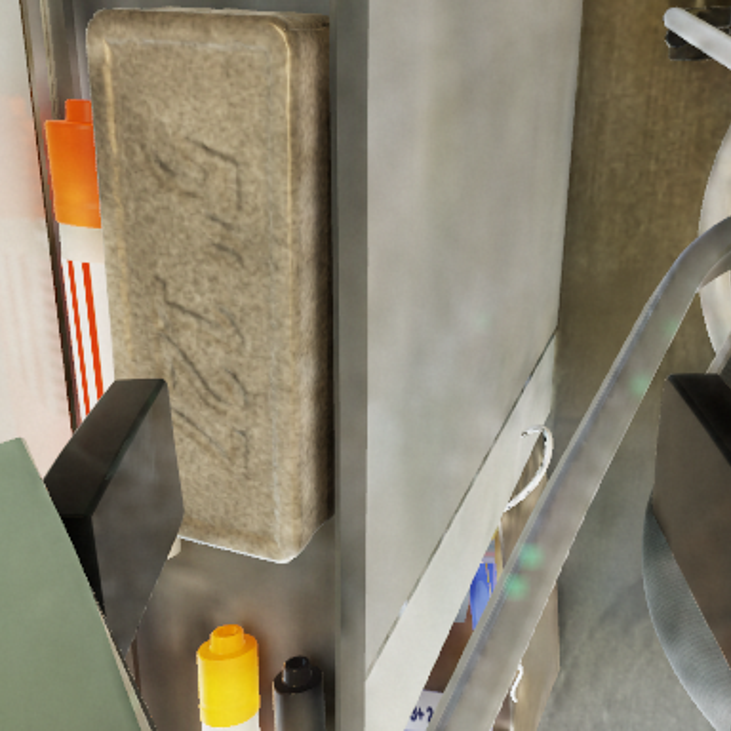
Centering the tool tip on the point at (x=217, y=261) calls for a sideways translation of 0.042m left.
For the fingertips to be even with the point at (x=217, y=261), the arm must advance 0.081m.
The side-to-side move that centers the gripper on the point at (x=375, y=166) is 0.011m left.
Along the gripper's pointing direction, the point at (x=375, y=166) lies ahead of the fingertips by 0.343m.
